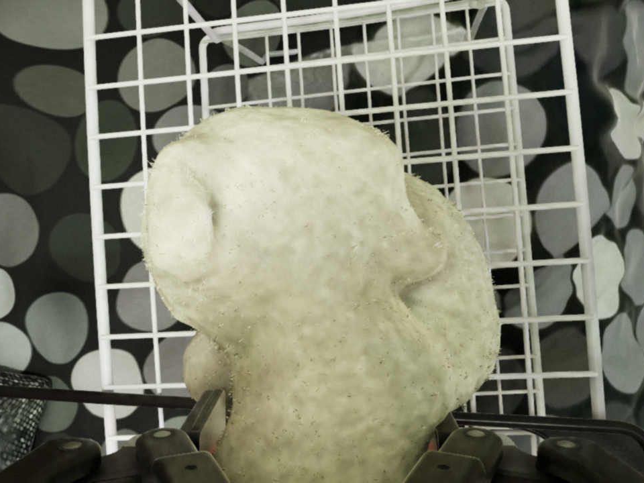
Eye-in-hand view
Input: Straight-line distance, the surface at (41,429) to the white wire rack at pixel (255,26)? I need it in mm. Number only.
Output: 499
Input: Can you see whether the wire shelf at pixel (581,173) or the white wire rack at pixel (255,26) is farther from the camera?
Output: white wire rack
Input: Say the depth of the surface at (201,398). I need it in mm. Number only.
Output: 187
